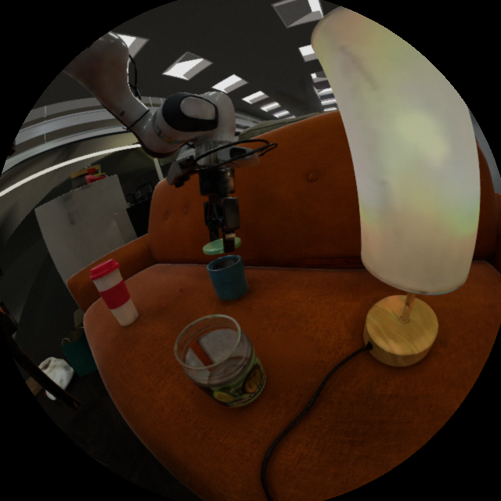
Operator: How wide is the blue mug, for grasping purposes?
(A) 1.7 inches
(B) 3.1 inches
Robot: (B)
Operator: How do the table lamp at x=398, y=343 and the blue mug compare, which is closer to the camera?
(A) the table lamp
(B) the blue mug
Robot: (A)
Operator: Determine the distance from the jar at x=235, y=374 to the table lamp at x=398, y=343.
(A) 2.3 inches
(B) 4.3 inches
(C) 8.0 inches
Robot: (C)
